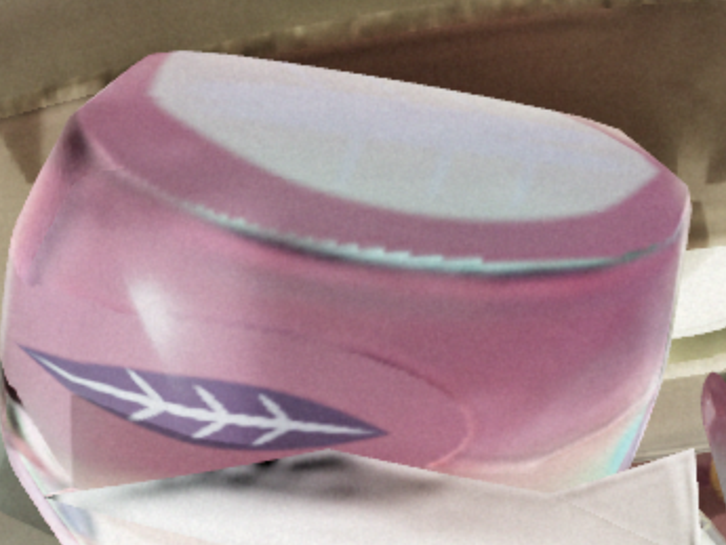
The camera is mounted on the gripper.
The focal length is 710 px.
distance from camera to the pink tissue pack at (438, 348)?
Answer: Somewhere near 6.9 cm.
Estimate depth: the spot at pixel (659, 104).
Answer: 8.7 cm from the camera.
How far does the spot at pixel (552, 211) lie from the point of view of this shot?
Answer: It's about 6.4 cm away.
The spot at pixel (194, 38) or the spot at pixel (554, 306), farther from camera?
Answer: the spot at pixel (194, 38)
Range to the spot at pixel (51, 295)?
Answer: 6.4 cm.
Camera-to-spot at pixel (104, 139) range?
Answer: Maybe 5.6 cm.
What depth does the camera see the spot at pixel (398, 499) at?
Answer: Approximately 7.8 cm.
